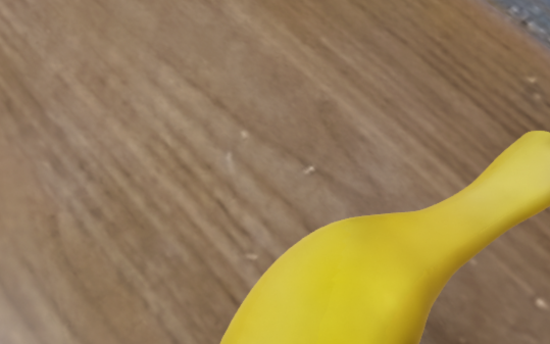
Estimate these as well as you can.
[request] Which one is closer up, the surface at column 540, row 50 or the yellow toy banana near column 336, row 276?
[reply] The yellow toy banana near column 336, row 276.
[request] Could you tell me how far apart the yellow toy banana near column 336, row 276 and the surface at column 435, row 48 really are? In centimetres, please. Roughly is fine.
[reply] 14 centimetres.
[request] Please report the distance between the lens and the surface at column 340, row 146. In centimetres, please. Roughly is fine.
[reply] 23 centimetres.
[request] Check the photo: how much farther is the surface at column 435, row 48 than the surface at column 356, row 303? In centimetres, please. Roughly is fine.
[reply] 13 centimetres.
